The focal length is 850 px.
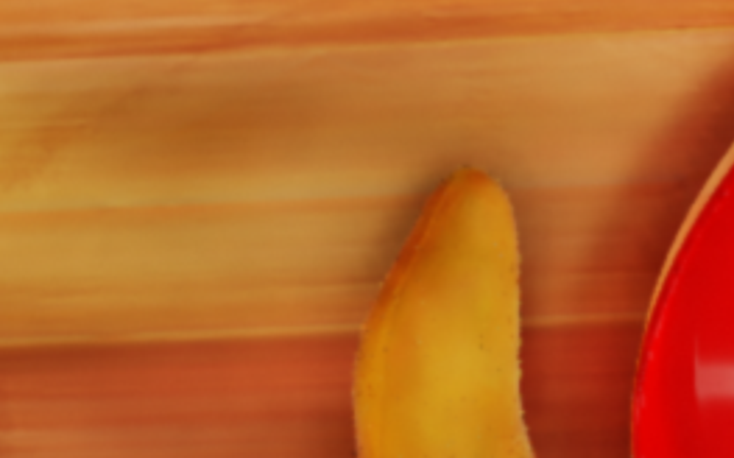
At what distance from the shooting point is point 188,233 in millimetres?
163

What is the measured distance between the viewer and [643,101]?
14.4 cm

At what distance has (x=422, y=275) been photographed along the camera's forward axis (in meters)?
0.144

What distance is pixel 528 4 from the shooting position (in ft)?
0.448

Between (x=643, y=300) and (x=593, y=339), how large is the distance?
0.042 feet

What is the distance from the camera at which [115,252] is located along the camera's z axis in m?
0.166

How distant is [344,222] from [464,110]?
3.1 cm

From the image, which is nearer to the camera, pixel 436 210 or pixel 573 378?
pixel 436 210

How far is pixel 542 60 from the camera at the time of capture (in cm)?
14.1

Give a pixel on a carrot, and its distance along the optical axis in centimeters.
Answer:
(422, 442), 14.9 centimeters

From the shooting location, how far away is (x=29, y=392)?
18.5cm

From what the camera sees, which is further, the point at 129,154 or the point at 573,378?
the point at 573,378

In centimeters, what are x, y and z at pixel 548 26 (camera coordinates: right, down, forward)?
(3.0, -3.4, 13.8)

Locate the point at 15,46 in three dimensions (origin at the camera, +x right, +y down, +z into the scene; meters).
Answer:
(-0.060, -0.031, 0.146)

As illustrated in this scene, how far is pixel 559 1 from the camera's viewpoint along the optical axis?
13.6 centimetres

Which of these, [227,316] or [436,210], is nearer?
[436,210]

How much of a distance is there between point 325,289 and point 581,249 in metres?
0.050

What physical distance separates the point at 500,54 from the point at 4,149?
0.090m
